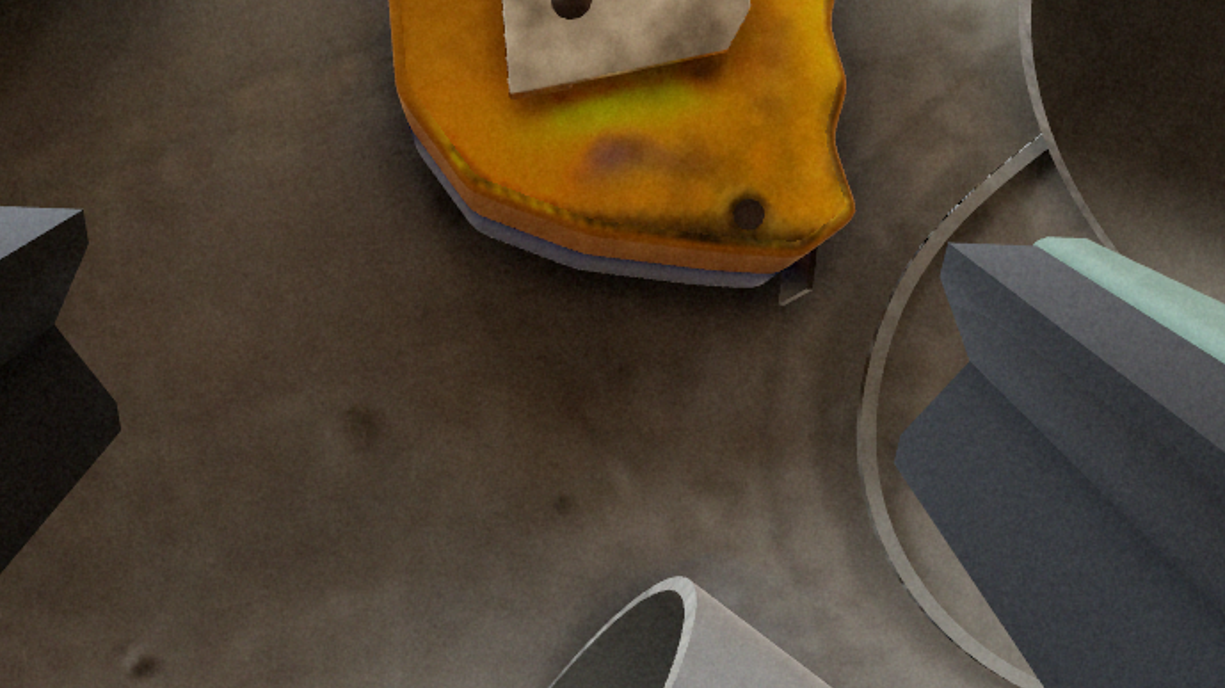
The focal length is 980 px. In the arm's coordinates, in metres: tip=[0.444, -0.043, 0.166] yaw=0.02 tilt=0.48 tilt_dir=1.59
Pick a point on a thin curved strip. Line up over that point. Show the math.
Thin curved strip: at (888, 331)
Spot straight below the gripper: (514, 363)
Gap right in the image ≈ 0.065 m
Gap up in the image ≈ 0.008 m
Image right, in the arm's axes = (cos(yaw), sin(yaw)) = (cos(0.02), sin(0.02)) = (1.000, 0.020)
Image up, in the arm's axes = (-sin(yaw), cos(yaw)) = (-0.020, 1.000)
Move = gap right * image right + gap up * image up = 0.065 * (1.000, 0.020) + 0.008 * (-0.020, 1.000) = (0.065, 0.009) m
Goal = tip + move = (0.444, -0.043) + (0.065, 0.009) = (0.509, -0.034) m
Length of the move = sqrt(0.065^2 + 0.009^2) = 0.066 m
Lined up to begin with (within 0.02 m)? 0.066 >= 0.02, so no
